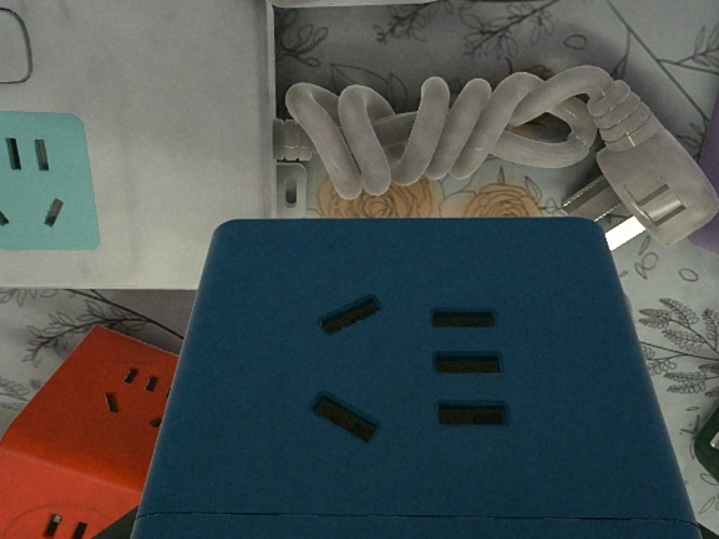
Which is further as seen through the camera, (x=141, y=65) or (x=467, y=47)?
(x=467, y=47)

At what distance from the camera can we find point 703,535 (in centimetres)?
6.5

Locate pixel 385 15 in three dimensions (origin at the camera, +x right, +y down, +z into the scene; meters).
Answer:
(0.007, -0.072, 0.156)

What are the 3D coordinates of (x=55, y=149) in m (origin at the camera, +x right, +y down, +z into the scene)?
(-0.073, -0.029, 0.135)

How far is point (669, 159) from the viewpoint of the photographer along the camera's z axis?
0.144 metres

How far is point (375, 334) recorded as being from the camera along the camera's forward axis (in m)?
0.068

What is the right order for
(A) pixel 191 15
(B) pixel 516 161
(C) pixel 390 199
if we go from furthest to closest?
(C) pixel 390 199
(B) pixel 516 161
(A) pixel 191 15

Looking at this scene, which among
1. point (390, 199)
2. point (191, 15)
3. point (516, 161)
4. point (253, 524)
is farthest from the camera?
point (390, 199)

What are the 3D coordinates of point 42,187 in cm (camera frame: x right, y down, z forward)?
(-7.8, -2.0, 13.8)

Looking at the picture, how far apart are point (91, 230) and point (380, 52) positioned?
0.093 m

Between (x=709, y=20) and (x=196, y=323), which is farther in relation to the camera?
(x=709, y=20)

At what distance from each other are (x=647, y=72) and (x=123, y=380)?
182 mm

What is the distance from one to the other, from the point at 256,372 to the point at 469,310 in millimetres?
27

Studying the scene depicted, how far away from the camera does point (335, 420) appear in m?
0.065

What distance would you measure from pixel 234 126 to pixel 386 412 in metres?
0.096

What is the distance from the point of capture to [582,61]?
0.164 meters

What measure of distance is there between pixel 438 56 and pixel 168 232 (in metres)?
0.091

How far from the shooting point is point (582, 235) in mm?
76

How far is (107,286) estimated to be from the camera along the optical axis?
0.150 meters

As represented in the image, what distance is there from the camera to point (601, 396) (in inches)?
2.41

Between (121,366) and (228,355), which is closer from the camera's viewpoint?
(228,355)

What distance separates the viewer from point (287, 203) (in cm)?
17.1

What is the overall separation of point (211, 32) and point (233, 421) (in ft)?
0.325
